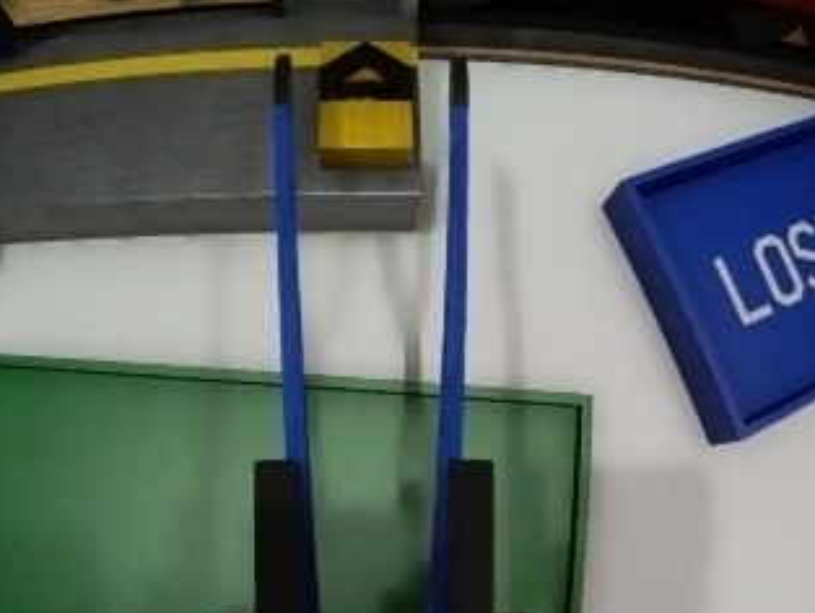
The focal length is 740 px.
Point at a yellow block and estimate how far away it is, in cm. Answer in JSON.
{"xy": [369, 92], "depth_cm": 22.7}
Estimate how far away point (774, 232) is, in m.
0.273
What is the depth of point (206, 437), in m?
0.260
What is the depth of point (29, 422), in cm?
26.1
